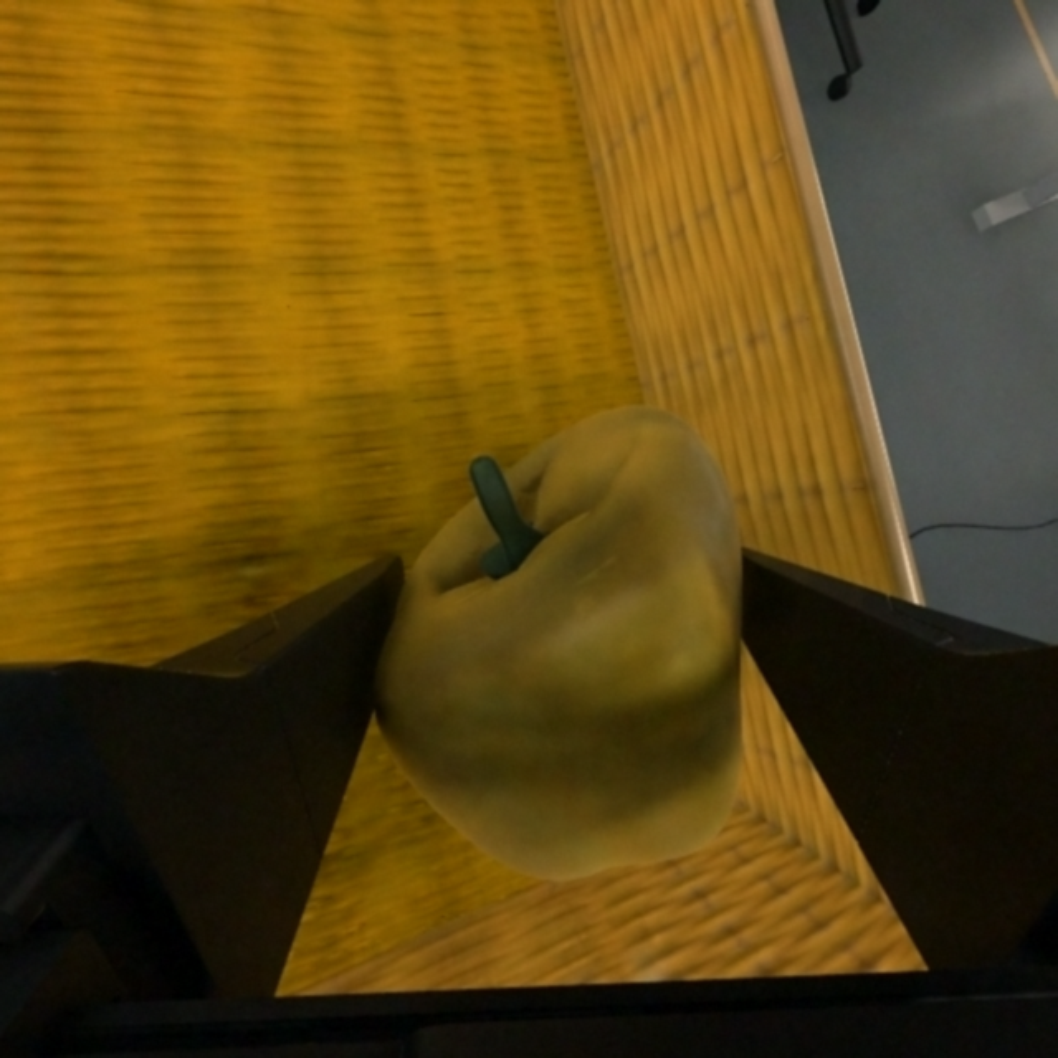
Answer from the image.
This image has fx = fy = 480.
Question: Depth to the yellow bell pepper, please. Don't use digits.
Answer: Seven centimetres.

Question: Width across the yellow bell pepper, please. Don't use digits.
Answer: Six centimetres.

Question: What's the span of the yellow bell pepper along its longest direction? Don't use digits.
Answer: Nine centimetres.

